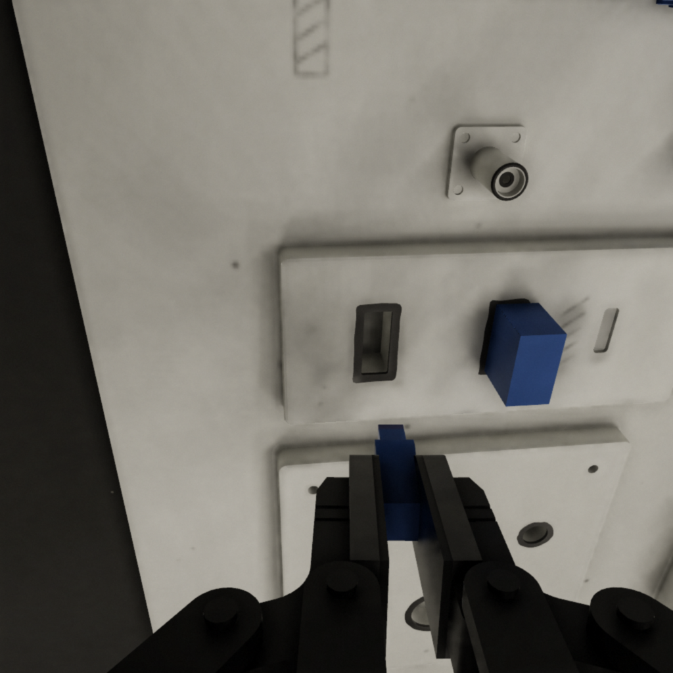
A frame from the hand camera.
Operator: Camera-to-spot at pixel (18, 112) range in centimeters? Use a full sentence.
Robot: The spot at pixel (18, 112) sits 13.3 cm from the camera.
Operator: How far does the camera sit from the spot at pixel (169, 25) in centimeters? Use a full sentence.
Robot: The spot at pixel (169, 25) is at a depth of 12.2 cm.
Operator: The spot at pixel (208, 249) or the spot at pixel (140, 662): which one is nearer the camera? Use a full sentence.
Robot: Out of the spot at pixel (208, 249) and the spot at pixel (140, 662), closest to the camera is the spot at pixel (140, 662).
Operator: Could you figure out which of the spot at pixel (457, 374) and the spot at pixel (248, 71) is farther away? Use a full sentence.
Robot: Between the spot at pixel (457, 374) and the spot at pixel (248, 71), the more distant from the lens is the spot at pixel (457, 374).
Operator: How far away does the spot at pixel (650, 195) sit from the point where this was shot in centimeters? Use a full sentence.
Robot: From where the picture was taken, the spot at pixel (650, 195) is about 15.5 cm away.
